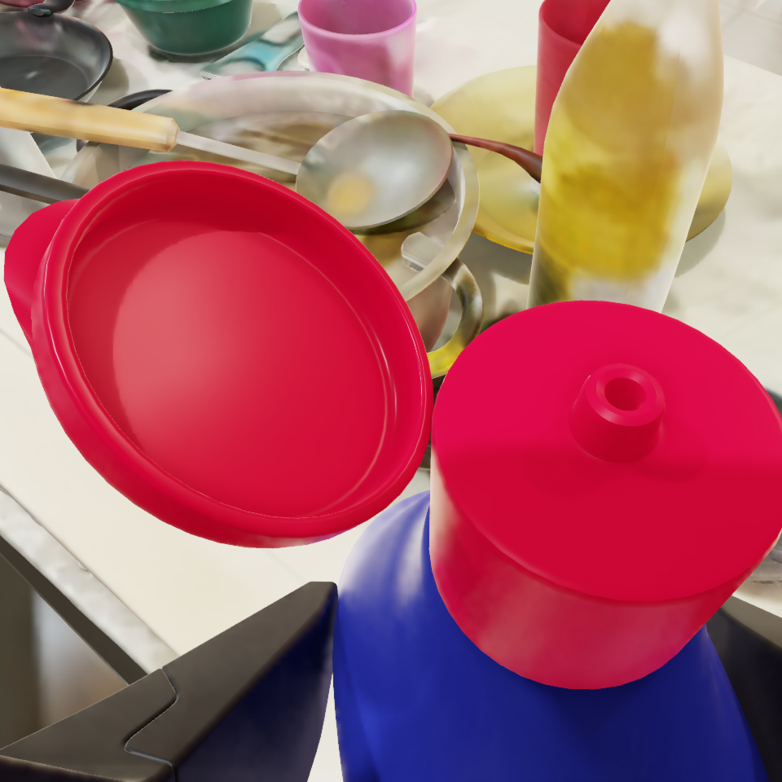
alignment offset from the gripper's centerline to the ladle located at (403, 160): 1.3 in left; 4.1 in up
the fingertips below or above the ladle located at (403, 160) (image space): below
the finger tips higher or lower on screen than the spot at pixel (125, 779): higher
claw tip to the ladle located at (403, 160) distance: 13.8 in
